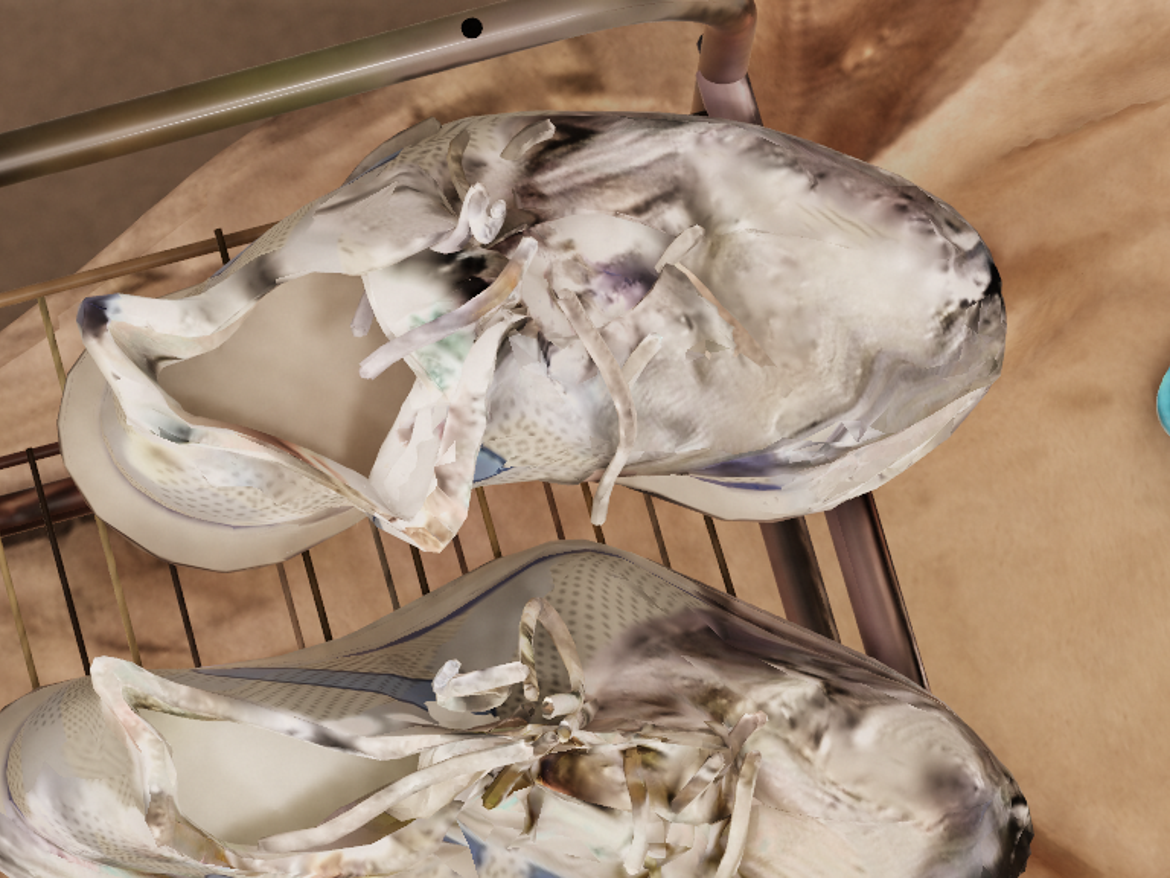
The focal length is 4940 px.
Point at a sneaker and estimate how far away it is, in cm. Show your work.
Location: (596, 308)
Endpoints: (70, 368), (1002, 282)
Apparent span = sqrt((1002 - 70)^2 + (368 - 282)^2) = 936 px
True span ≈ 24.9 cm
Distance = focal length * true span / apparent span = 4940 * 24.9 / 936 = 131.4 cm
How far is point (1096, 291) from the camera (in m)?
1.68
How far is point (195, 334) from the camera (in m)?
1.25
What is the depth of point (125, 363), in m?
1.25
